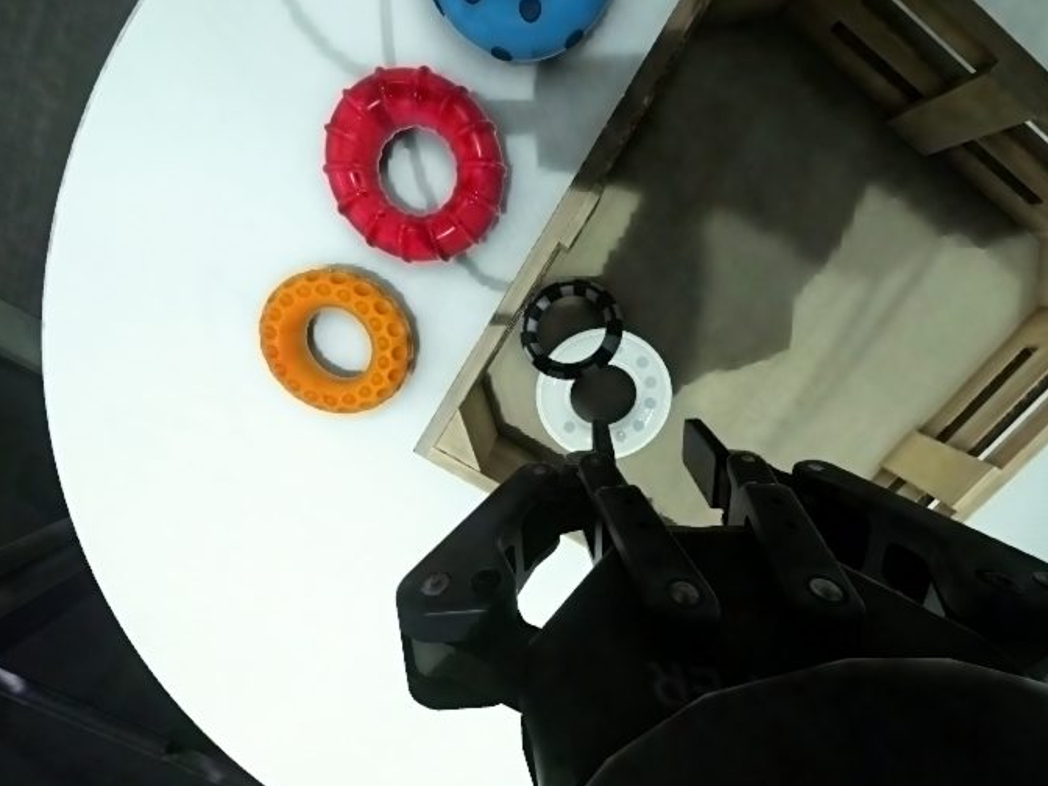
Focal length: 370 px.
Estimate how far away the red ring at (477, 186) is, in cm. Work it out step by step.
Physical size ≈ 9.0 cm
Edges: (324, 164), (503, 164)
Apparent size = 503 - 324 = 179 px
Distance = focal length * physical size / apparent size = 370 * 9.0 / 179 = 18.6 cm
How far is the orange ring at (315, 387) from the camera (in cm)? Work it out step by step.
Physical size ≈ 8.4 cm
Edges: (336, 269), (336, 412)
Apparent size = 412 - 269 = 143 px
Distance = focal length * physical size / apparent size = 370 * 8.4 / 143 = 21.7 cm
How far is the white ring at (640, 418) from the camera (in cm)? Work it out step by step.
Physical size ≈ 6.9 cm
Edges: (640, 338), (640, 449)
Apparent size = 449 - 338 = 111 px
Distance = focal length * physical size / apparent size = 370 * 6.9 / 111 = 23.0 cm
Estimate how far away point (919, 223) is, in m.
0.22
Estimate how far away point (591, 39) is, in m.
0.20
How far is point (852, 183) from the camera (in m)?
0.21
